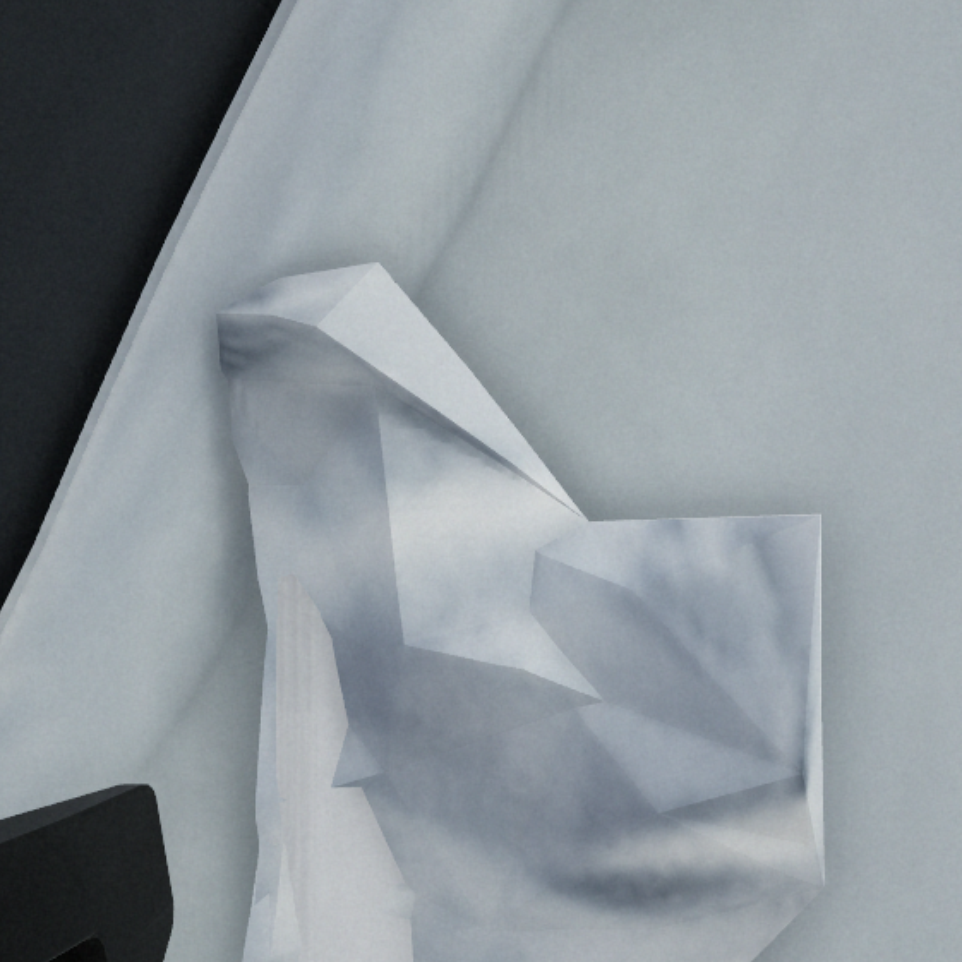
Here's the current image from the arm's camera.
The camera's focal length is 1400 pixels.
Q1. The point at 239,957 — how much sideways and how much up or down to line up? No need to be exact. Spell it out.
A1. left by five centimetres; down by three centimetres

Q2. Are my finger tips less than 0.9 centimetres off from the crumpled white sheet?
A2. no

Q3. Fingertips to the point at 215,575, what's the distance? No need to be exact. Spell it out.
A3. six centimetres

